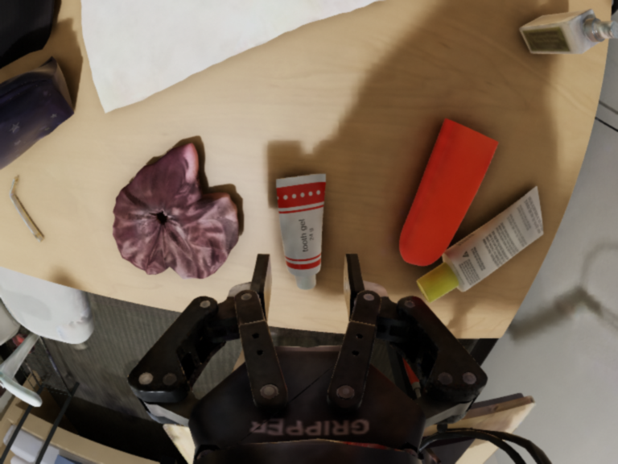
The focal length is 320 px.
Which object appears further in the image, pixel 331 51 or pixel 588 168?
pixel 588 168

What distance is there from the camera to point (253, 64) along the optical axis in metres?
0.18

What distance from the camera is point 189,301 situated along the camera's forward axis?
0.873ft

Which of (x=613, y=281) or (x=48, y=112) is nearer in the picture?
(x=48, y=112)

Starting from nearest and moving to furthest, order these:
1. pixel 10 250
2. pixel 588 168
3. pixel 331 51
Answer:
pixel 331 51, pixel 10 250, pixel 588 168

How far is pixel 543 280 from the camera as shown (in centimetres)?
101.4

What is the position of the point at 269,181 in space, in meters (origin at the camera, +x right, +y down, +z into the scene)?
(-0.027, -0.035, 0.218)

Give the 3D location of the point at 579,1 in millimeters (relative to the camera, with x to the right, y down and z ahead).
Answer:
(217, -185, 142)

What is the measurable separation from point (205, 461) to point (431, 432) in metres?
0.55

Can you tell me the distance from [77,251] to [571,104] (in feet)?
1.47

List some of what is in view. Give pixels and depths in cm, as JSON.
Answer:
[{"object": "white tube", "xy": [487, 241], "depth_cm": 21.5}, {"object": "small white bottle", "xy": [550, 40], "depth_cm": 13.9}, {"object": "purple scrunchie", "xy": [175, 242], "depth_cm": 22.0}]

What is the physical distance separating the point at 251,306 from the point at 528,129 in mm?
230

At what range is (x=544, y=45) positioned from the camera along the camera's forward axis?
0.486 feet

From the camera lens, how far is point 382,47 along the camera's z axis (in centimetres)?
17.6

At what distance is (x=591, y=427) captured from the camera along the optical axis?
59.7cm

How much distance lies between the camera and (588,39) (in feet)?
0.38

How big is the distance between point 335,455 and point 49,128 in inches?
10.91

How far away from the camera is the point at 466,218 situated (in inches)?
9.09
